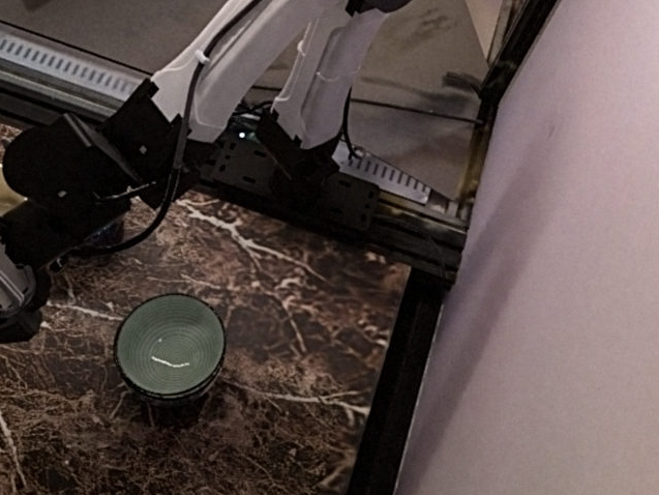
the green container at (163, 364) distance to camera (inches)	36
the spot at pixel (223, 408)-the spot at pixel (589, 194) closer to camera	spot at pixel (589, 194)
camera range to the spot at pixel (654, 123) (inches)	21
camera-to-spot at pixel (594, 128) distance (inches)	26
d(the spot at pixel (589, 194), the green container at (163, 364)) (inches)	19
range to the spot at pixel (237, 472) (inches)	35
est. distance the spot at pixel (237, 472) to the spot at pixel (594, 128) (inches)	20
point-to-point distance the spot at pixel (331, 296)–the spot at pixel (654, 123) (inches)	21
